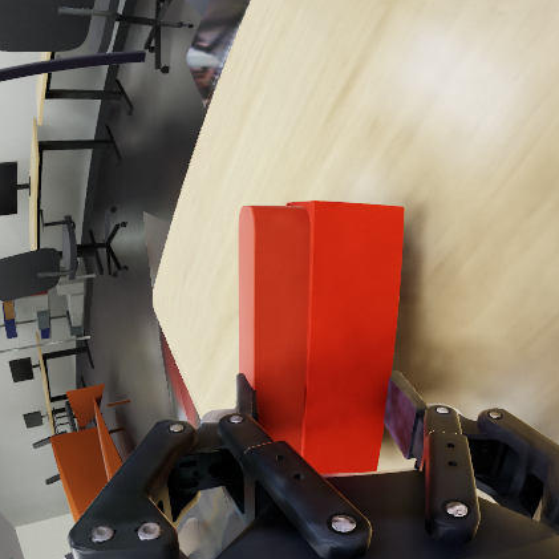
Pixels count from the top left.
Q: Work out how far the spot at pixel x=518, y=497 is from the camera's viewpoint. Use a full sentence.
A: The range from the camera to the spot at pixel x=518, y=497 is 3.9 in.
Q: Work out how far the spot at pixel x=319, y=110 is from the camera's viewpoint. Use a full sentence.
A: The range from the camera to the spot at pixel x=319, y=110 is 8.4 in.
Q: Work out how far the spot at pixel x=440, y=321 is from the camera's viewpoint. Use a full sentence.
A: The range from the camera to the spot at pixel x=440, y=321 is 6.5 in.
